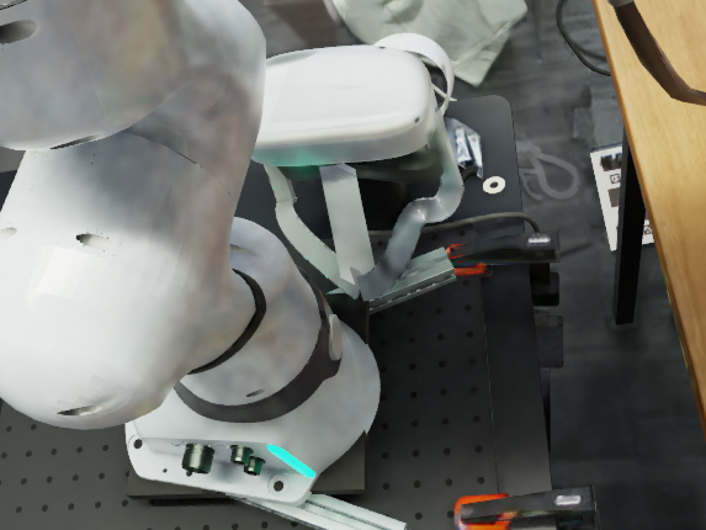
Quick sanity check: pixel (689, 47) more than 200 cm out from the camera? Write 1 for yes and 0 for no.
0
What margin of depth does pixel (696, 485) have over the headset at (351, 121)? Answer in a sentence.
Seen from the camera, pixel (696, 485) lies further off than the headset at (351, 121) by about 82.9 cm.
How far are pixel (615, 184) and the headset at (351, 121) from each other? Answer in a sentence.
Going straight from pixel (615, 184) to the headset at (351, 121) covers 121.5 cm.
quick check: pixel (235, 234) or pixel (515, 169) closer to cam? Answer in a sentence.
In this photo, of pixel (235, 234) and pixel (515, 169), the one closer to the camera is pixel (235, 234).
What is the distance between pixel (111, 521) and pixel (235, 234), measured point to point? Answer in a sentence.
The direct distance between pixel (111, 521) and pixel (235, 234) works out to 35.2 cm.
